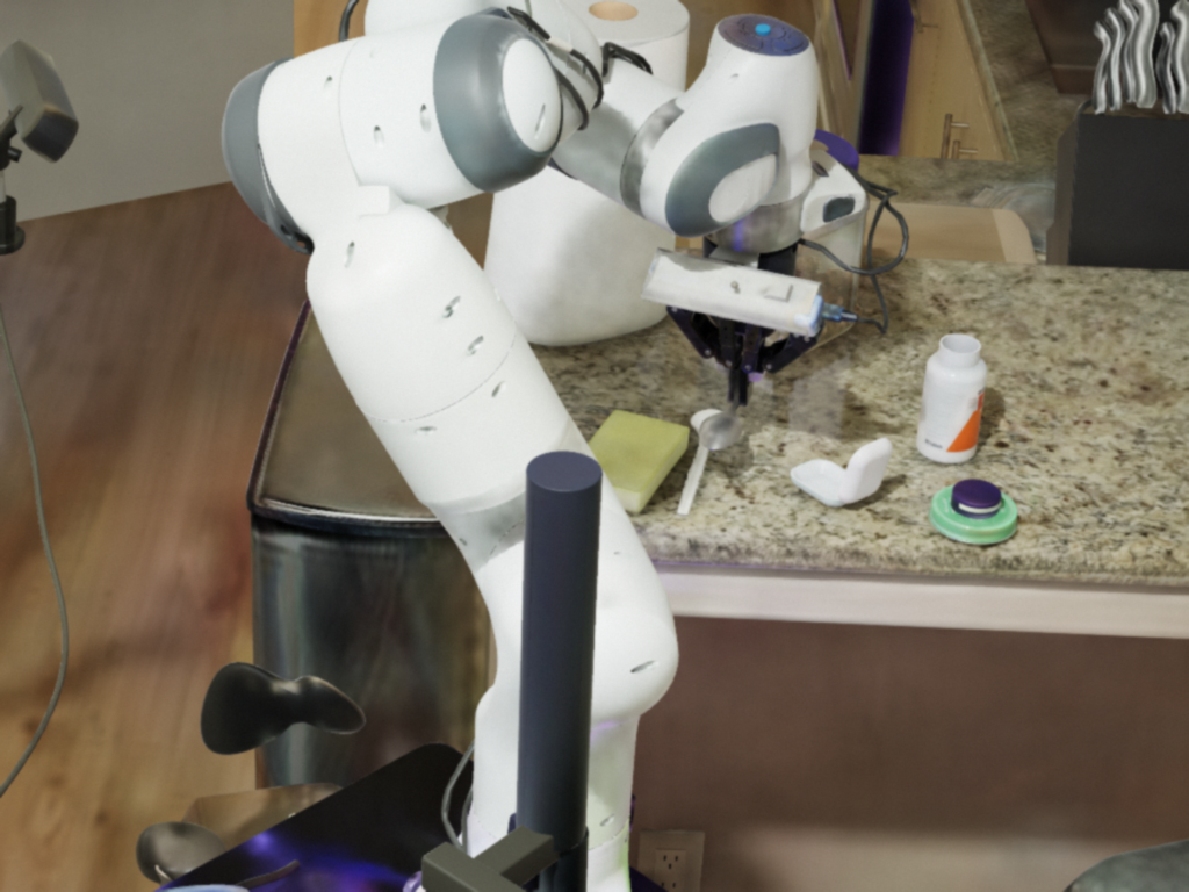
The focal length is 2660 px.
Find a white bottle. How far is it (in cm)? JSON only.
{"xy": [949, 376], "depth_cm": 219.4}
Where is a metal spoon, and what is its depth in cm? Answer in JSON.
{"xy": [727, 426], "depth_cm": 214.6}
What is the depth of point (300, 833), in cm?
214.2
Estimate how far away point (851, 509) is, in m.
2.169
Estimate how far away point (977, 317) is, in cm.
246.2
